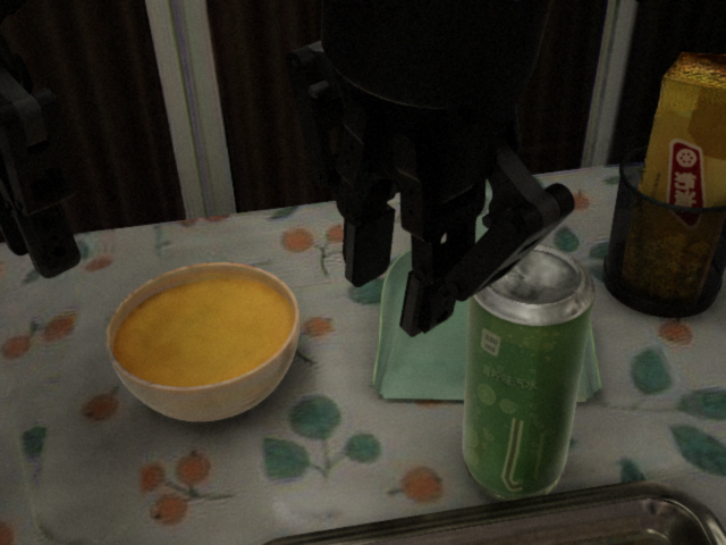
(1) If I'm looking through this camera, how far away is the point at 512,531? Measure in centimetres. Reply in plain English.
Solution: I'd say 42.7 centimetres.
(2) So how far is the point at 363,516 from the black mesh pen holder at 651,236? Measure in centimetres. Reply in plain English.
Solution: About 25.7 centimetres, straight-line.
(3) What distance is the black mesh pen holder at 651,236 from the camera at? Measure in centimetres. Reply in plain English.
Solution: Estimated at 53.3 centimetres.
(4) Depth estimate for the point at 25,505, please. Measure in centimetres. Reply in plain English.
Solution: Approximately 46.5 centimetres.
